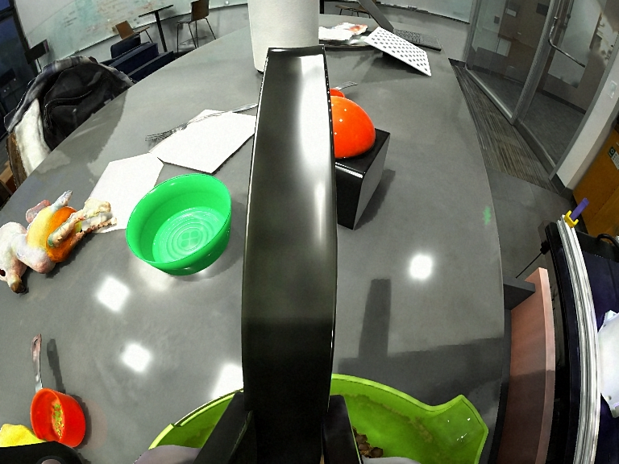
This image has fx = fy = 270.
Which would the camera see as farther away: the red measuring cup seen at (65, 418) or the white napkin seen at (233, 129)? Use a full sentence.
Between the red measuring cup seen at (65, 418) and the white napkin seen at (233, 129), the object deeper in the scene is the white napkin.

In terms of distance to the camera, which is greater: the black ladle seen at (292, 321) or the small green bowl seen at (172, 220)? Use a full sentence.
Out of the black ladle seen at (292, 321) and the small green bowl seen at (172, 220), the one further from the camera is the small green bowl.

How far back from the lens is the silver fork seen at (175, 130)? Use a full sentence.
In camera coordinates, the silver fork seen at (175, 130) has a depth of 0.440 m.

Now determine: the spot at pixel (437, 340) or the spot at pixel (434, 70), which is farther from the camera? Use a full sentence.
Between the spot at pixel (434, 70) and the spot at pixel (437, 340), the one that lies farther from the camera is the spot at pixel (434, 70).

Compute the depth of the white rectangular panel seen at (406, 50) in camera coordinates. Use a full sentence.
The distance from the camera to the white rectangular panel seen at (406, 50) is 0.681 m.

I want the one farther from the camera, the spot at pixel (80, 234) or the spot at pixel (557, 256). Use a full sentence.
Measured from the camera, the farther of the spot at pixel (80, 234) and the spot at pixel (557, 256) is the spot at pixel (557, 256).

